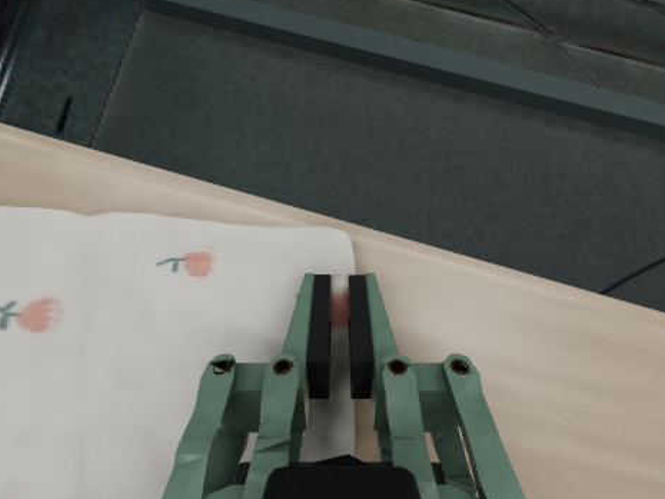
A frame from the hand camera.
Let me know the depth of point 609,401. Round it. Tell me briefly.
Maybe 17cm.
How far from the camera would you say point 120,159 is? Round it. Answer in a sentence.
That's 19cm.
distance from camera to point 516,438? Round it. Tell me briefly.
About 17cm from the camera.
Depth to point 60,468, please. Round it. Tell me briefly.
16cm or so.
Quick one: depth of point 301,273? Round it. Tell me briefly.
About 17cm.
